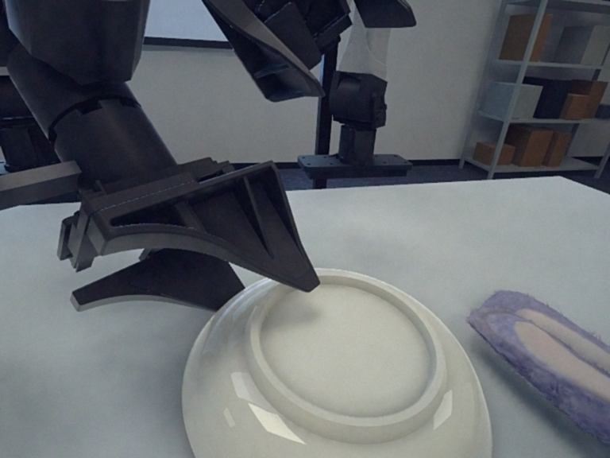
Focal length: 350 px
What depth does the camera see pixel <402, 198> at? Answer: 51.5 centimetres.
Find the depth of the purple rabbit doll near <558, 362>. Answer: 20.4 centimetres.
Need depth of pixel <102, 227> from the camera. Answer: 13.7 centimetres.
